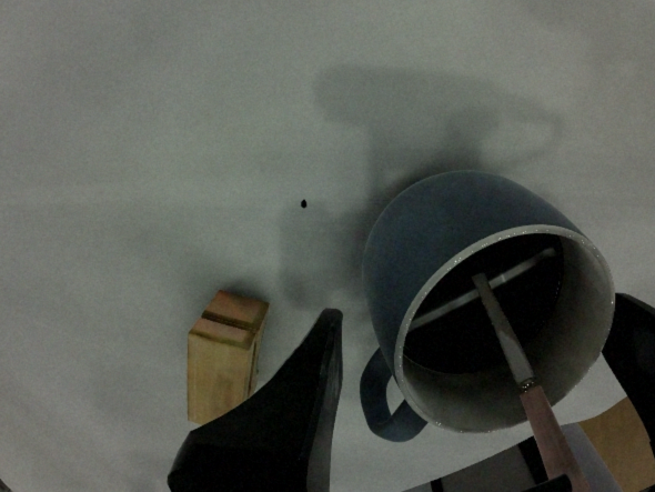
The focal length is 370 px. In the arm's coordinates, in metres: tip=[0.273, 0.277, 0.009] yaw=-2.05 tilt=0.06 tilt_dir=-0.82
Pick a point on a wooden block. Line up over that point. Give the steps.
Wooden block: at (217, 349)
Spot straight below the gripper: (462, 292)
Error right in the image ~ -0.105 m
Error up in the image ~ -0.028 m
Image right, in the arm's axes = (cos(yaw), sin(yaw)) = (cos(-2.05), sin(-2.05)) = (-0.461, -0.887)
Image up, in the arm's axes = (-sin(yaw), cos(yaw)) = (0.887, -0.461)
Move = error right * image right + error up * image up = -0.105 * (-0.461, -0.887) + (-0.028) * (0.887, -0.461) = (0.024, 0.106) m
Target = tip + move = (0.273, 0.277) + (0.024, 0.106) = (0.297, 0.383) m
Length of the move = sqrt(0.024**2 + 0.106**2) = 0.109 m
Lined up before the move (within 0.02 m)? 0.109 >= 0.02, so no
